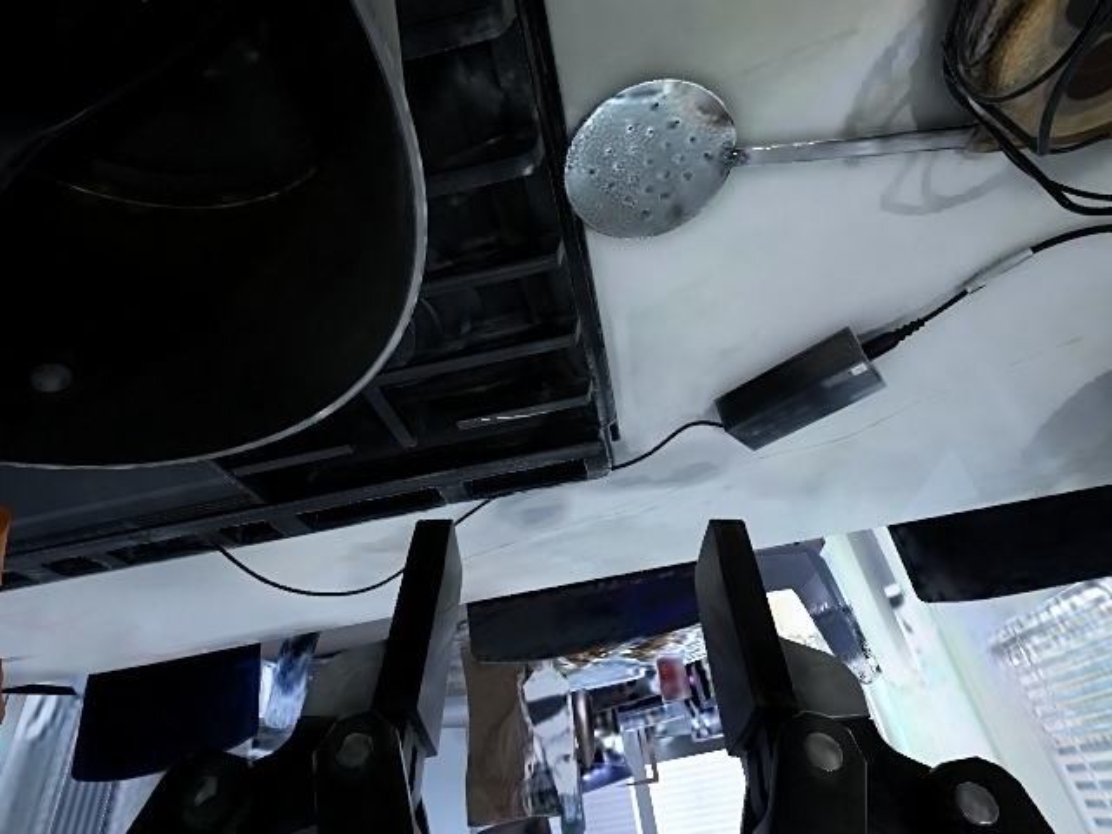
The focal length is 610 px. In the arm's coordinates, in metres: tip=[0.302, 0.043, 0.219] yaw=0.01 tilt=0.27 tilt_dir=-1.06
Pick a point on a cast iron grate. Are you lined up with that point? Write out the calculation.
Cast iron grate: at (530, 160)
Where the gripper would land: (503, 69)
Error right in the image ≈ 0.009 m
Error up in the image ≈ -0.030 m
Image right, in the arm's axes = (cos(yaw), sin(yaw)) = (cos(0.01), sin(0.01)) = (1.000, 0.010)
Image up, in the arm's axes = (-sin(yaw), cos(yaw)) = (-0.010, 1.000)
Move = error right × image right + error up × image up = 0.009 × (1.000, 0.010) + (-0.030) × (-0.010, 1.000) = (0.009, -0.030) m
Goal = tip + move = (0.302, 0.043) + (0.009, -0.030) = (0.311, 0.013) m
Distance to move = √(0.009² + (-0.030)²) = 0.031 m
Lined up (within 0.02 m)? 0.031 ≥ 0.02, so no
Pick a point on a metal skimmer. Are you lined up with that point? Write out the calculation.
Metal skimmer: at (589, 143)
Where the gripper would land: (503, 69)
Error right in the image ≈ 0.039 m
Error up in the image ≈ -0.040 m
Image right, in the arm's axes = (cos(yaw), sin(yaw)) = (cos(0.01), sin(0.01)) = (1.000, 0.010)
Image up, in the arm's axes = (-sin(yaw), cos(yaw)) = (-0.010, 1.000)
Move = error right × image right + error up × image up = 0.039 × (1.000, 0.010) + (-0.040) × (-0.010, 1.000) = (0.039, -0.040) m
Goal = tip + move = (0.302, 0.043) + (0.039, -0.040) = (0.341, 0.003) m
Distance to move = √(0.039² + (-0.040)²) = 0.056 m
Lined up (within 0.02 m)? 0.056 ≥ 0.02, so no
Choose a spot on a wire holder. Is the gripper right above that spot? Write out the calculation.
Wire holder: at (1003, 143)
Where the gripper would land: (503, 69)
Error right in the image ≈ 0.219 m
Error up in the image ≈ -0.031 m
Image right, in the arm's axes = (cos(yaw), sin(yaw)) = (cos(0.01), sin(0.01)) = (1.000, 0.010)
Image up, in the arm's axes = (-sin(yaw), cos(yaw)) = (-0.010, 1.000)
Move = error right × image right + error up × image up = 0.219 × (1.000, 0.010) + (-0.031) × (-0.010, 1.000) = (0.219, -0.029) m
Goal = tip + move = (0.302, 0.043) + (0.219, -0.029) = (0.521, 0.014) m
Distance to move = √(0.219² + (-0.029)²) = 0.221 m
Lined up (within 0.02 m)? 0.221 ≥ 0.02, so no
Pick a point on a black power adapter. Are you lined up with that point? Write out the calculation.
Black power adapter: at (777, 393)
Where the gripper would land: (503, 69)
Error right in the image ≈ 0.186 m
Error up in the image ≈ -0.236 m
Image right, in the arm's axes = (cos(yaw), sin(yaw)) = (cos(0.01), sin(0.01)) = (1.000, 0.010)
Image up, in the arm's axes = (-sin(yaw), cos(yaw)) = (-0.010, 1.000)
Move = error right × image right + error up × image up = 0.186 × (1.000, 0.010) + (-0.236) × (-0.010, 1.000) = (0.188, -0.234) m
Goal = tip + move = (0.302, 0.043) + (0.188, -0.234) = (0.490, -0.191) m
Distance to move = √(0.188² + (-0.234)²) = 0.300 m
Lined up (within 0.02 m)? 0.300 ≥ 0.02, so no
